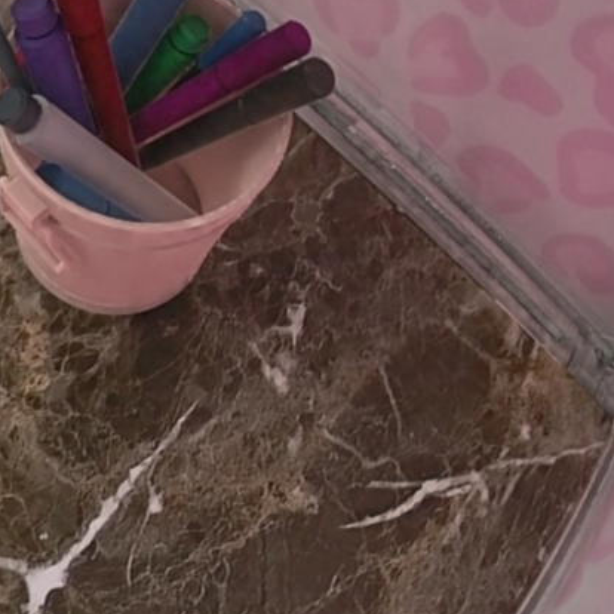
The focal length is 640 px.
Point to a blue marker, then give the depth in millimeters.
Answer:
(144,17), 185 millimeters

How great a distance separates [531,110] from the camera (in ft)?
1.126

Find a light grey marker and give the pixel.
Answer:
(123, 190)

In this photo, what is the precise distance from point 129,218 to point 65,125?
58 millimetres

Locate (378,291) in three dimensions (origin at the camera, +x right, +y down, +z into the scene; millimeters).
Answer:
(36, -7, 322)

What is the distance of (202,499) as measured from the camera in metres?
0.268

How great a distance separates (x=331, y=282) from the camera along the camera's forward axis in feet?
1.028

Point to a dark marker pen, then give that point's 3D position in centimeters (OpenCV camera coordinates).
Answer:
(183, 144), at (-4.4, -5.7, 21.9)

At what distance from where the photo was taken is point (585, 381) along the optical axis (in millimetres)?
380

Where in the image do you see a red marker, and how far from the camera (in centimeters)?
[106,114], 19.6 centimeters

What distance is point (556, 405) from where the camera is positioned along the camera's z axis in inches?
13.69

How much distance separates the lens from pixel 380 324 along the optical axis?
31.8 cm

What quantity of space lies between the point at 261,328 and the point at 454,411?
0.109m

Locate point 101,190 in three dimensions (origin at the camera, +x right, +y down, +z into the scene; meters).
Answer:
(-0.068, -0.038, 0.204)

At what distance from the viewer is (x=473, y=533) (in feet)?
1.020

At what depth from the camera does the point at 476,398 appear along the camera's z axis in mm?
329

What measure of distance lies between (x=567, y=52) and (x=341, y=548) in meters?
0.267
